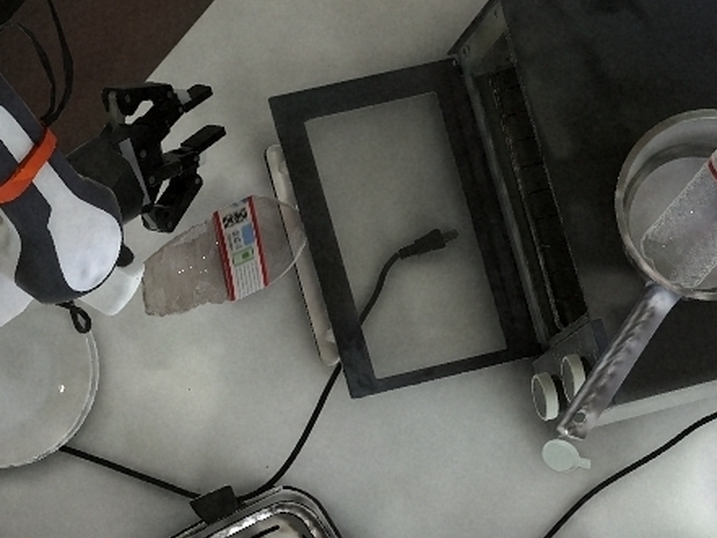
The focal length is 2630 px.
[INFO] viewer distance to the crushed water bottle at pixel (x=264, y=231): 2.31 meters
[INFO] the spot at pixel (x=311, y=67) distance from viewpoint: 2.39 meters
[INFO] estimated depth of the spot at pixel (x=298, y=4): 2.40 meters
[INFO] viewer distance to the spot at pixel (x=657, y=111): 2.19 meters
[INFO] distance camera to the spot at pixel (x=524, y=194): 2.29 meters
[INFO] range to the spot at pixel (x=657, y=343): 2.16 meters
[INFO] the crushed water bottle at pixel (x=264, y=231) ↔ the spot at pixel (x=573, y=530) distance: 0.38 meters
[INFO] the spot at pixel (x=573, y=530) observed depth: 2.33 meters
